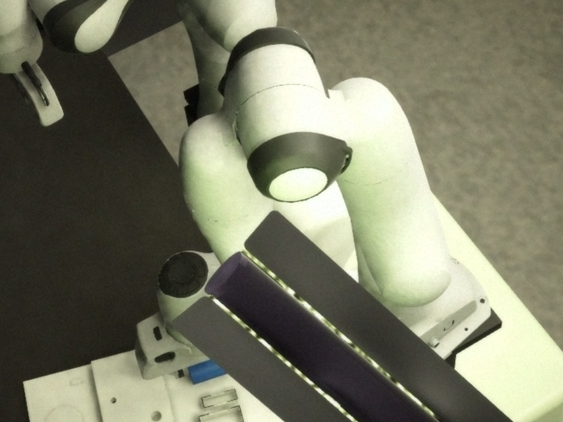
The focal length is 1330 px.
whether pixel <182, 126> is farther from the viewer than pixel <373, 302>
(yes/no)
yes
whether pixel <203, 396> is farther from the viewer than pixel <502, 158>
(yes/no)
no
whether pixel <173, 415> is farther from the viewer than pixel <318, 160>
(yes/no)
yes
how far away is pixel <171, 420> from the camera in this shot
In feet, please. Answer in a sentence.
From the lens, pixel <171, 420> is about 6.7 ft away.
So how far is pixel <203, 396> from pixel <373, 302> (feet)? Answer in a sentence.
Going straight from pixel <203, 396> to pixel <373, 302> covers 2.8 ft.
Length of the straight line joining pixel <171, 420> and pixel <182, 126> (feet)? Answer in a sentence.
In the real scene, pixel <171, 420> and pixel <182, 126> are separated by 5.1 ft, point to point.
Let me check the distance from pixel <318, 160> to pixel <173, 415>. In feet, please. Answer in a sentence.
The estimated distance from pixel <173, 415> to pixel <318, 160> is 2.3 ft.
